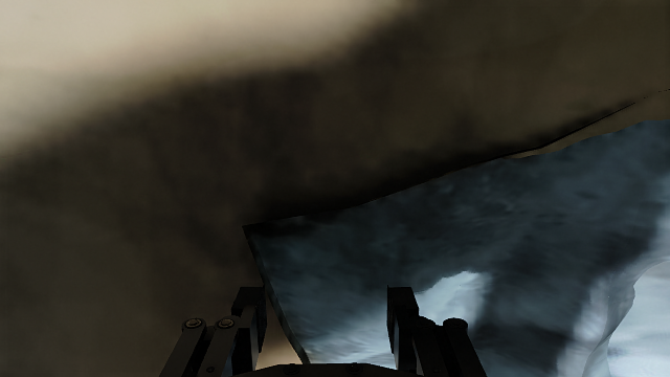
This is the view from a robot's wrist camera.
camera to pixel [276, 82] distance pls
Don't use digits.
one hundred sixty-two millimetres

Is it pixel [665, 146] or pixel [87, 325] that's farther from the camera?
pixel [87, 325]

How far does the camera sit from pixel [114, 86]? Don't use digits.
one hundred sixty-three millimetres

